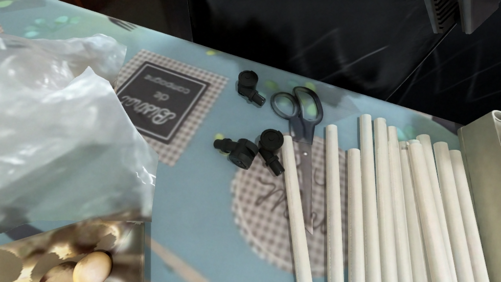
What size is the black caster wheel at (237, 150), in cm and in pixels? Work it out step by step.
Actual size: about 5.3 cm
Edge pixels: (218, 139), (253, 159)
Size in the image = sqrt((253 - 218)^2 + (159 - 139)^2) = 40 px
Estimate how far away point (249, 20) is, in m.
0.360
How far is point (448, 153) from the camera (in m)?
0.282
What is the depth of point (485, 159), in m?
0.265
